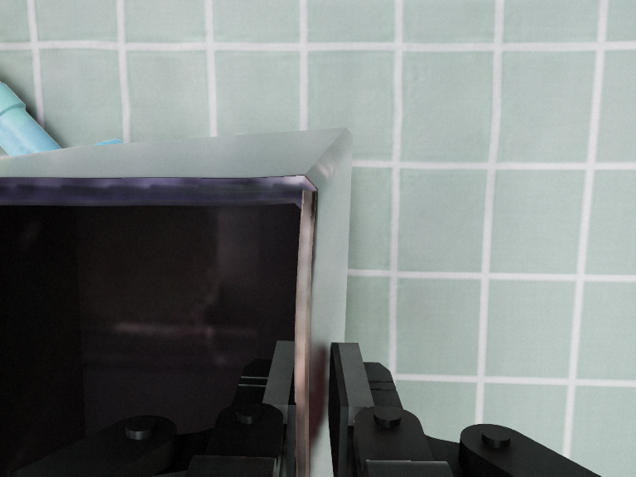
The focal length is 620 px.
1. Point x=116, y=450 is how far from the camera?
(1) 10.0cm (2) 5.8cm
1
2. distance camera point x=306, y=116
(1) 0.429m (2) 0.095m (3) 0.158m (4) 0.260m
4
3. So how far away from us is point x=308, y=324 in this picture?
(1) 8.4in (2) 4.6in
2
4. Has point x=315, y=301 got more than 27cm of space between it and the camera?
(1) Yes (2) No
2
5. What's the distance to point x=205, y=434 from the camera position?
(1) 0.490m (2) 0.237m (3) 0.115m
3
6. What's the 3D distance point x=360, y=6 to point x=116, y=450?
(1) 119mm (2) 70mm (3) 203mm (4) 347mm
3
